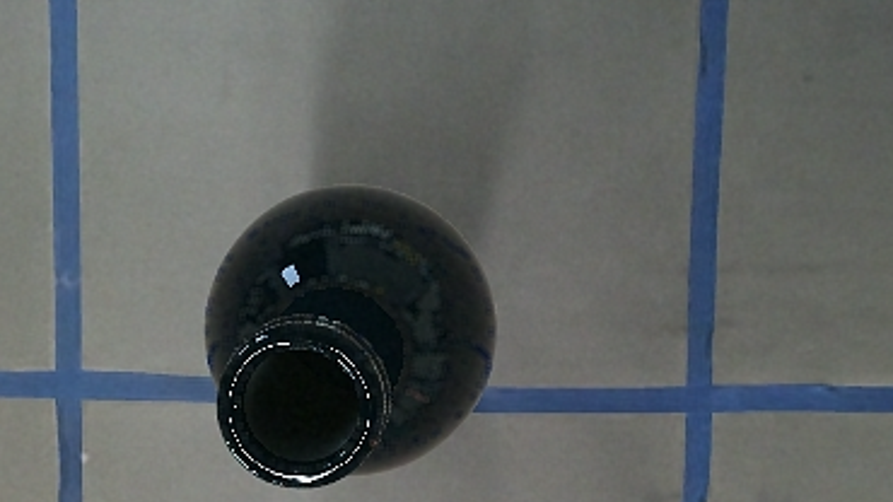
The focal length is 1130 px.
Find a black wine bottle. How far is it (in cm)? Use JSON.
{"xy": [353, 341], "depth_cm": 17.8}
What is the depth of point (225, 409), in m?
0.177
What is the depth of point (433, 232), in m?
0.261
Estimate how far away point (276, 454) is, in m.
0.182
